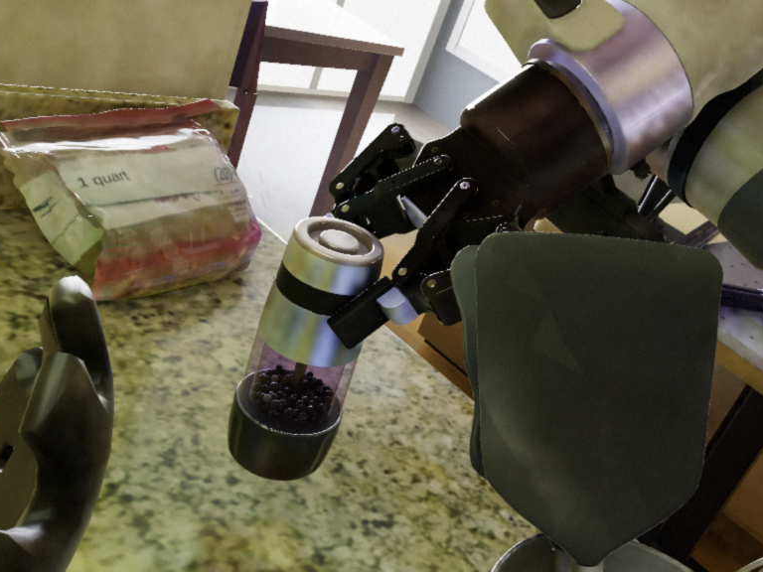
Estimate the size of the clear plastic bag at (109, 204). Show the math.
Actual size ≈ 16.9 cm
Edge pixels: (32, 214), (246, 189)
Apparent size = √((246 − 32)² + (214 − 189)²) = 215 px
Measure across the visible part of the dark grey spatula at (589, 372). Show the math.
Actual size ≈ 11.1 cm
Edge pixels: (571, 563), (602, 236)
Apparent size = √((602 − 571)² + (563 − 236)²) = 328 px
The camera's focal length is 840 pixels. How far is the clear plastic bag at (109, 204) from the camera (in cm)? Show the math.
Distance = focal length × actual size ÷ apparent size = 840 × 16.9 ÷ 215 = 66.0 cm
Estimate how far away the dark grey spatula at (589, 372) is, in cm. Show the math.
Distance = focal length × actual size ÷ apparent size = 840 × 11.1 ÷ 328 = 28.4 cm
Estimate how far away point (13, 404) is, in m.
0.146
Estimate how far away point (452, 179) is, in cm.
45.1
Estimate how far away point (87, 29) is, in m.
0.663
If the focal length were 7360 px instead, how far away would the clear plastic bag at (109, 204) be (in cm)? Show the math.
Distance = focal length × actual size ÷ apparent size = 7360 × 16.9 ÷ 215 = 578.5 cm
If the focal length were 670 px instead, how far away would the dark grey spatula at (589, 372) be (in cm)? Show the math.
Distance = focal length × actual size ÷ apparent size = 670 × 11.1 ÷ 328 = 22.7 cm
